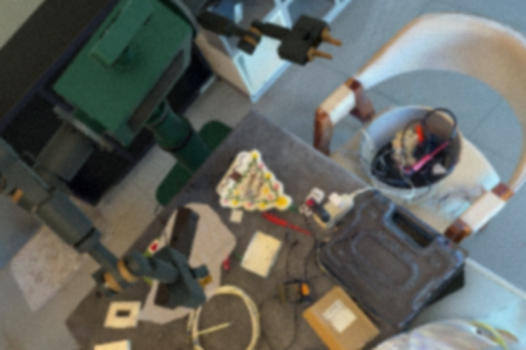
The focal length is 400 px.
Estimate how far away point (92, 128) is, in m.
0.982
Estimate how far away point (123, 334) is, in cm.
119.6
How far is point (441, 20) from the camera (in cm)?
110.1
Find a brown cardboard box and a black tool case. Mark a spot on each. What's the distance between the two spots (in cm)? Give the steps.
Brown cardboard box: pixel (355, 330), depth ≈ 93.2 cm
Black tool case: pixel (411, 275), depth ≈ 86.1 cm
Gap across the image ≈ 17.2 cm
Depth gap = 93.2 - 86.1 = 7.1 cm
Straight-line distance = √(gap across the image² + depth gap²) = √(17.2² + 7.1²) = 18.6 cm
